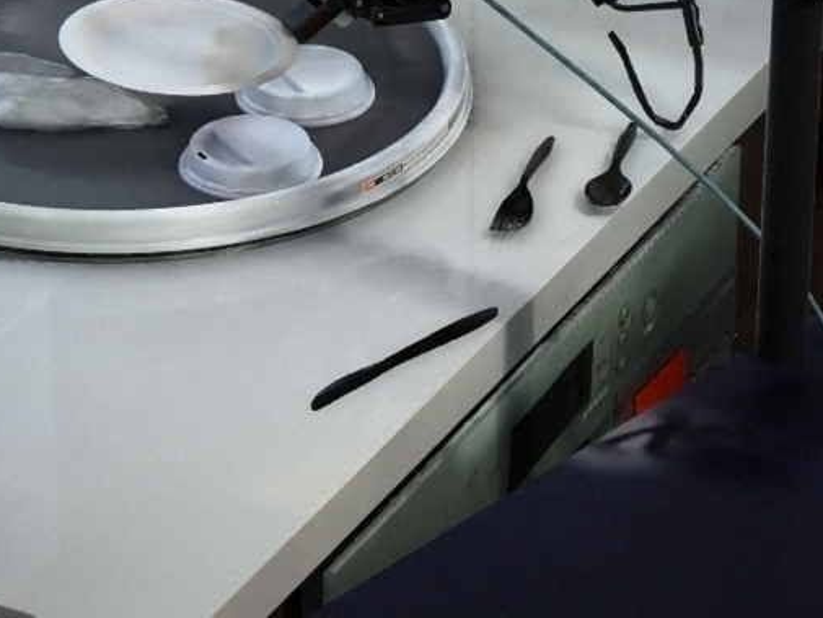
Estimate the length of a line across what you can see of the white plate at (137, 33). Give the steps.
True size ≈ 15.2 cm
Edges: (60, 44), (297, 44)
Size in the image = 297 − 60 = 237 px
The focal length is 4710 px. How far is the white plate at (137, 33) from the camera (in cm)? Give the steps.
Distance from the camera = focal length × true size ÷ size in the image = 4710 × 15.2 ÷ 237 = 302.1 cm
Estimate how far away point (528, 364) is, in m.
2.949
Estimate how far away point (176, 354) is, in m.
2.851
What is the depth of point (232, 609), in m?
2.616
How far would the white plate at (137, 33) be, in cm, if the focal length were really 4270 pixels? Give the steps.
Distance from the camera = focal length × true size ÷ size in the image = 4270 × 15.2 ÷ 237 = 273.9 cm
